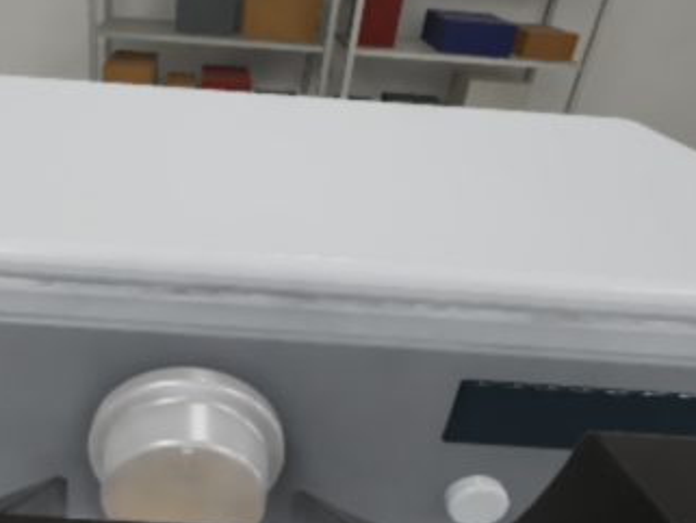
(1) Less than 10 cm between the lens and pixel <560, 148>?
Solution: No
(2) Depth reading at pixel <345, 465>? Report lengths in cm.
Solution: Roughly 16.6 cm
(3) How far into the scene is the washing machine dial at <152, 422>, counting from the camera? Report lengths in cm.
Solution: Roughly 13.0 cm
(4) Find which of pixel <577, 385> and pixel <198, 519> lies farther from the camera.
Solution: Pixel <577, 385>
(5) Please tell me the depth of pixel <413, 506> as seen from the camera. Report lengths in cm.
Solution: Roughly 17.9 cm
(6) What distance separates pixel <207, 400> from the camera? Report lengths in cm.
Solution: Roughly 13.7 cm
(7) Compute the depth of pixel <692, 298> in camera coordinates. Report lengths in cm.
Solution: Roughly 15.6 cm
